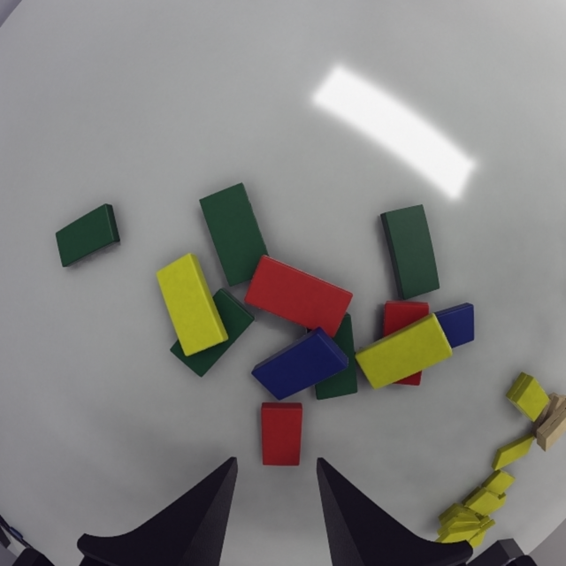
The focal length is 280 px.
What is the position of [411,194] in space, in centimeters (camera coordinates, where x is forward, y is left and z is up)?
(12.3, -6.5, 4.5)

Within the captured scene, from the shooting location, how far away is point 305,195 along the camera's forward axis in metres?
0.124

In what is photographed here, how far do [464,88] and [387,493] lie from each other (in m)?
0.275

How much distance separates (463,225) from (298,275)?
0.096 m

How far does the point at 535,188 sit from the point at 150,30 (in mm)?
272

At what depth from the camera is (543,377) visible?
13.8 cm

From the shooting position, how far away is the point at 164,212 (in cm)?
12.5

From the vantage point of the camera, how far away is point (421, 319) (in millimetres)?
112

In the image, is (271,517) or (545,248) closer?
(545,248)

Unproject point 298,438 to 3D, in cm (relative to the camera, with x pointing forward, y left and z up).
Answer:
(13.1, -0.8, -8.3)

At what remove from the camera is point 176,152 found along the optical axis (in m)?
0.121

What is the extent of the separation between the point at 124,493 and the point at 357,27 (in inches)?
14.42

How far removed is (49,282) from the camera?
129 mm

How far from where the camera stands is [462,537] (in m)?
0.125

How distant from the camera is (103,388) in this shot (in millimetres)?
137

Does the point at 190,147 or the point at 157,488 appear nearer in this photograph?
the point at 190,147

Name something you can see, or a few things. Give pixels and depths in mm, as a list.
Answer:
- blue domino brick (294,362): 117 mm
- yellow domino brick (428,341): 107 mm
- green domino brick (103,225): 118 mm
- red domino brick (279,422): 130 mm
